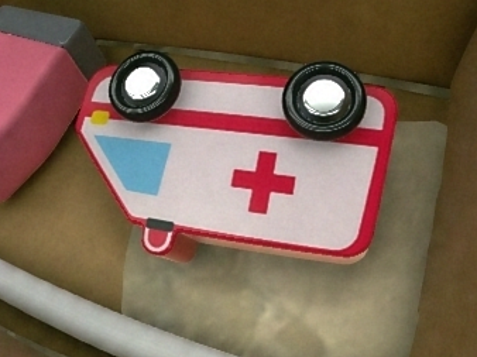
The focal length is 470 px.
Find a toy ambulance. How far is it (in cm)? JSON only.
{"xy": [287, 186], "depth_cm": 8.8}
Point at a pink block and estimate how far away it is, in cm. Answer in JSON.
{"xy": [21, 117], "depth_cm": 10.3}
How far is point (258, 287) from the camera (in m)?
0.100
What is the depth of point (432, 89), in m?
0.121
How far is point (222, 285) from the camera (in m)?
0.101
